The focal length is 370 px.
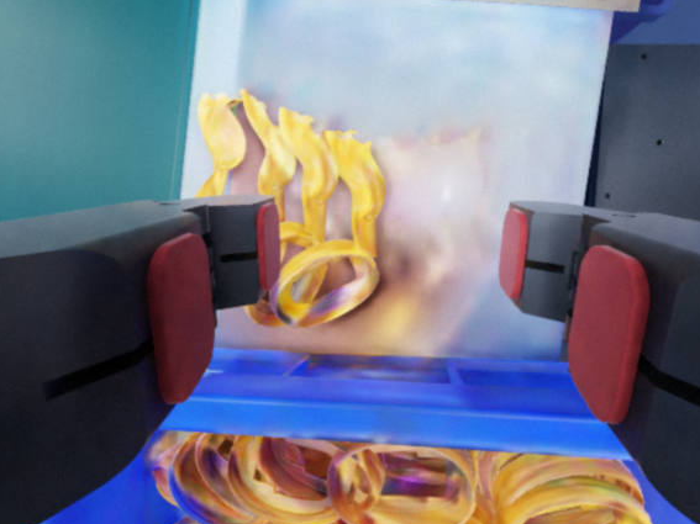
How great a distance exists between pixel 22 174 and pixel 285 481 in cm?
37.7

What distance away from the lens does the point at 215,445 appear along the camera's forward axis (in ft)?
0.941

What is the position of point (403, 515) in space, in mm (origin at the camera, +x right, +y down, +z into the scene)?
(34, 159, 231)

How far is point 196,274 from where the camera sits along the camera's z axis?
8.7cm

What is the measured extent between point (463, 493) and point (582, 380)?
0.185m

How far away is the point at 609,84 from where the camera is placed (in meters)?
0.592

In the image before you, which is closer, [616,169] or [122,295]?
[122,295]

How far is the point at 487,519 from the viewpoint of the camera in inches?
9.91

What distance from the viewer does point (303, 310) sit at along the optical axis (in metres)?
0.309

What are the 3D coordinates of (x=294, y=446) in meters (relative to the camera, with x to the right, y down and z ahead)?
(-0.041, 0.142, 0.287)

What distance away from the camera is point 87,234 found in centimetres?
6.6

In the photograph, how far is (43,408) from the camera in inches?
2.24

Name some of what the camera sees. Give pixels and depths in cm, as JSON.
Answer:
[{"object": "twisted yellow-orange strip", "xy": [361, 186], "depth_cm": 30.3}]

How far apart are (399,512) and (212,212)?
0.220 meters

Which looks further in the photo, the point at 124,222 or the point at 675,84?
the point at 675,84

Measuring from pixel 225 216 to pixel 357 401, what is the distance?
13.6 cm

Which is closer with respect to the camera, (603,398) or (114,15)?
(603,398)

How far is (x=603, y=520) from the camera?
226mm
